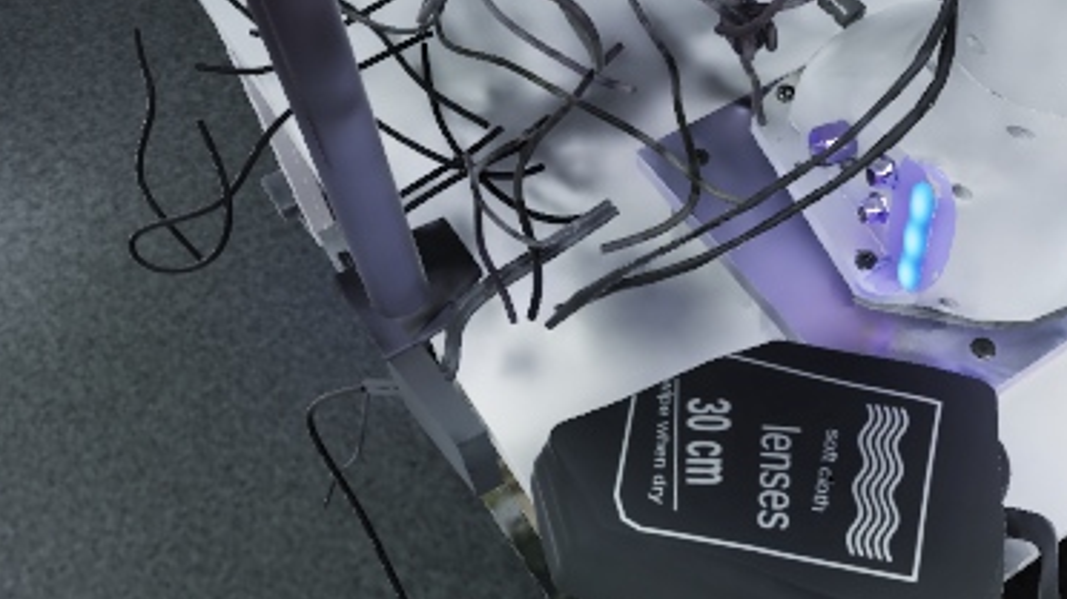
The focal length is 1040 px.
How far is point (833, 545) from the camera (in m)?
0.45
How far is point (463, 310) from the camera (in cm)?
59.5
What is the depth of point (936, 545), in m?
0.45
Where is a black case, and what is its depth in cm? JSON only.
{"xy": [902, 474], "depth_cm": 47.2}
